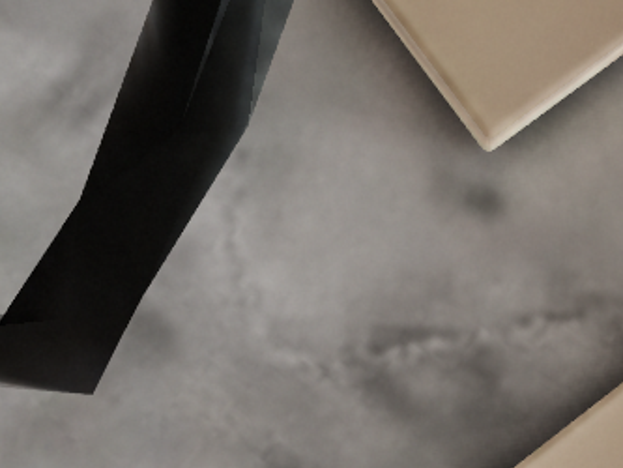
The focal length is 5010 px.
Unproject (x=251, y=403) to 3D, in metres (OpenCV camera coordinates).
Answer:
(-0.006, 0.018, 0.534)

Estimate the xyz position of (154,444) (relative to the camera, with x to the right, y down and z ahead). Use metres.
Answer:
(-0.017, 0.022, 0.534)

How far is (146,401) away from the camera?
0.53 metres

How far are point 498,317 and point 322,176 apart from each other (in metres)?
0.02

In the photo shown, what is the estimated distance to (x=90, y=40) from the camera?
0.54 metres

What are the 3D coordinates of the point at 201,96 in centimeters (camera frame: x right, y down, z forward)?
(-0.4, -0.5, 17.8)

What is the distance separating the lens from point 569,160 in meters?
0.54

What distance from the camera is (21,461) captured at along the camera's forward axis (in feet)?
1.75

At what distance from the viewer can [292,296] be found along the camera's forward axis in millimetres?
535

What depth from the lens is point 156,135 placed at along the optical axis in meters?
0.18

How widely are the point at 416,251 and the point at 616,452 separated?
3.4 cm

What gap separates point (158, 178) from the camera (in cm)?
18.1

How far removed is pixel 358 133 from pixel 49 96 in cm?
3.3

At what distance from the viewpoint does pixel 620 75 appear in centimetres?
53.6

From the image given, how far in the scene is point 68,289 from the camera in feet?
0.61
